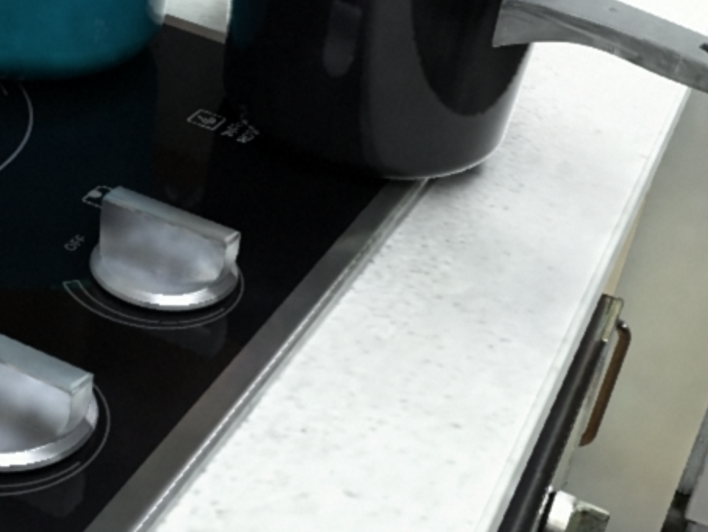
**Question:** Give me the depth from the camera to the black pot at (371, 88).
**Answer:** 41.4 cm

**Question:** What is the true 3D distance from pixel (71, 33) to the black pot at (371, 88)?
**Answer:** 10.7 cm

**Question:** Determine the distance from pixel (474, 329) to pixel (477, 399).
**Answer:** 3.3 cm

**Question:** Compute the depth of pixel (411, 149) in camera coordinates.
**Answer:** 42.9 cm

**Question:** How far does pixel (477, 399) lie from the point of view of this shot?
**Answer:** 35.7 cm

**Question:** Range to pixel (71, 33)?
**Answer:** 43.8 cm

